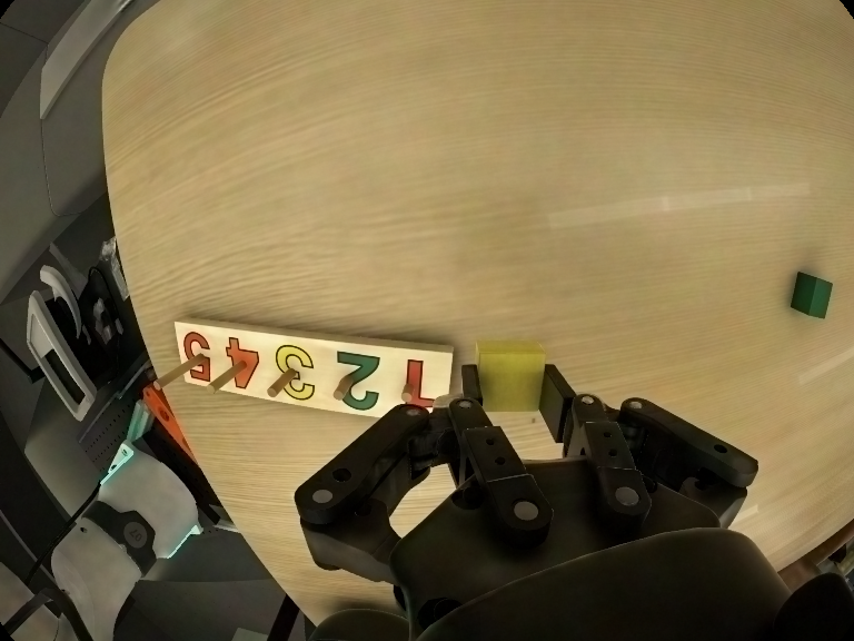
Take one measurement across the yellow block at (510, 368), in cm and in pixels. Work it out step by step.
Actual size ≈ 3.3 cm
Endpoints: (510, 340), (510, 411)
Size in the image = 411 − 340 = 71 px
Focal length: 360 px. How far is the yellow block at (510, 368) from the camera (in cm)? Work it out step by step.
Distance = focal length × actual size ÷ size in the image = 360 × 3.3 ÷ 71 = 16.7 cm
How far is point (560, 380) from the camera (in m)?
0.146
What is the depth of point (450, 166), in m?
0.197
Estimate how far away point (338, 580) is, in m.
0.336
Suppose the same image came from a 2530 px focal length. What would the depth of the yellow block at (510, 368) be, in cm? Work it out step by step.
Distance = focal length × actual size ÷ size in the image = 2530 × 3.3 ÷ 71 = 117.6 cm
